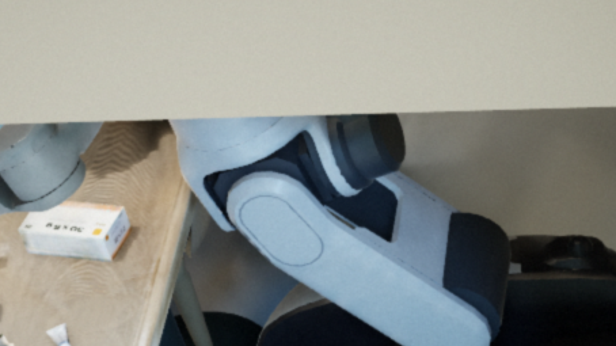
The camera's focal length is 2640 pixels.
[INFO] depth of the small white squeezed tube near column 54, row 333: 4.15 metres.
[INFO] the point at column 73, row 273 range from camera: 4.25 metres.
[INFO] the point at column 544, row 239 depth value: 4.59 metres.
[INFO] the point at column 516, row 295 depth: 4.52 metres.
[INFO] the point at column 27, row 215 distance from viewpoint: 4.31 metres.
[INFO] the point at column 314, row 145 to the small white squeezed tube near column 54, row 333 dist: 0.50 metres.
